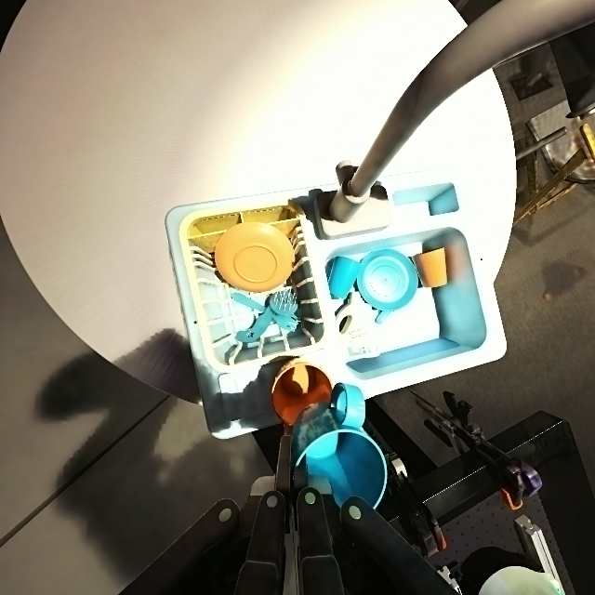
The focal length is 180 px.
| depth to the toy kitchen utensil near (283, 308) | 24.7 cm |
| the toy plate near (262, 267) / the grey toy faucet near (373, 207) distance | 14.8 cm |
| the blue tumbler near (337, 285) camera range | 24.8 cm |
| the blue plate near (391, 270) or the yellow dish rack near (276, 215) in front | The yellow dish rack |
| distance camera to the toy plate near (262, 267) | 22.8 cm |
